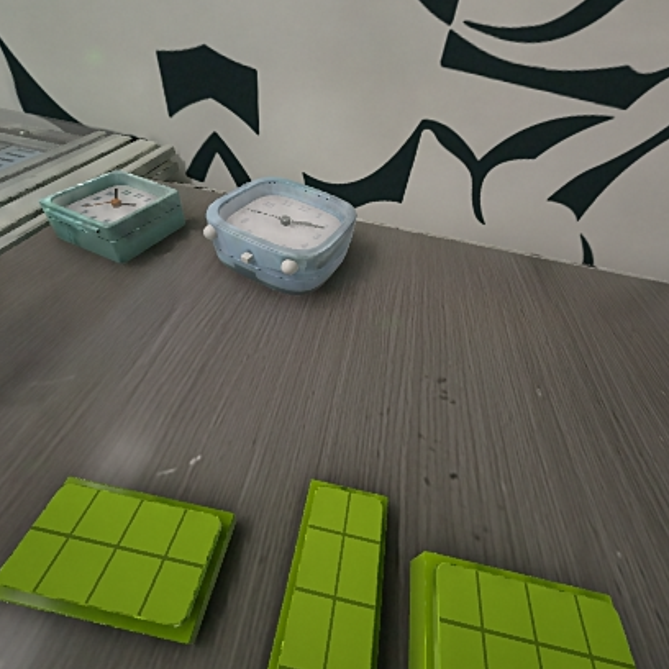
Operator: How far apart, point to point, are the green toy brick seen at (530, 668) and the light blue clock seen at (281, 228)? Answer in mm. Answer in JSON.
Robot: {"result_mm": 207}
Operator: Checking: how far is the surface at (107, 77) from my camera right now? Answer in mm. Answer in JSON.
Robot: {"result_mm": 287}
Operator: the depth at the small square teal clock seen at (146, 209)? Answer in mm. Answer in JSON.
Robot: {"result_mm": 214}
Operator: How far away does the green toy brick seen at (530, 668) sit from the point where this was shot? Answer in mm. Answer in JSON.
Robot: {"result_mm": 113}
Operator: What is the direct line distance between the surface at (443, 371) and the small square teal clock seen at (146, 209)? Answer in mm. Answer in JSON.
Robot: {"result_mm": 221}
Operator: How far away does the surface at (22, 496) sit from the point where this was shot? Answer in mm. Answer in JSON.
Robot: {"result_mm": 149}
